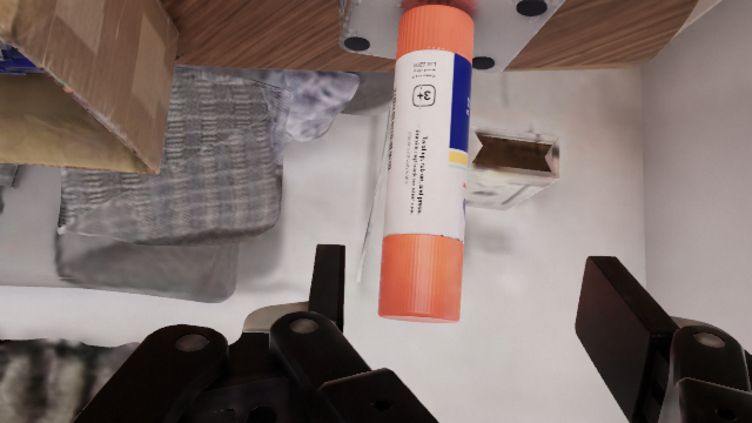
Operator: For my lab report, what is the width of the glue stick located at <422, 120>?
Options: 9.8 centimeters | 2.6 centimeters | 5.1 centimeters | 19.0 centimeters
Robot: 2.6 centimeters
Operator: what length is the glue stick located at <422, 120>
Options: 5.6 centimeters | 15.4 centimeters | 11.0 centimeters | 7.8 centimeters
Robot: 7.8 centimeters
